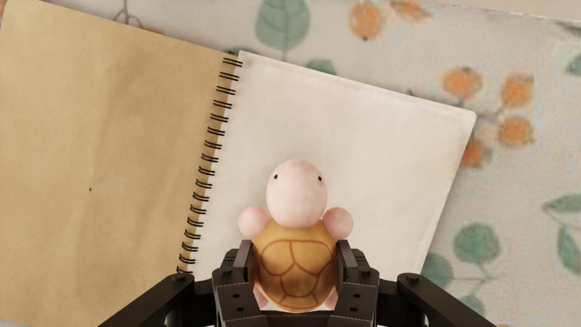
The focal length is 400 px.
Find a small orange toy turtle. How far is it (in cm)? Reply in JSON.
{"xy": [303, 267], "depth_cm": 18.5}
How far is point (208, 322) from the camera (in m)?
0.160
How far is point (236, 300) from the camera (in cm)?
13.3
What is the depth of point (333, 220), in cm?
19.8
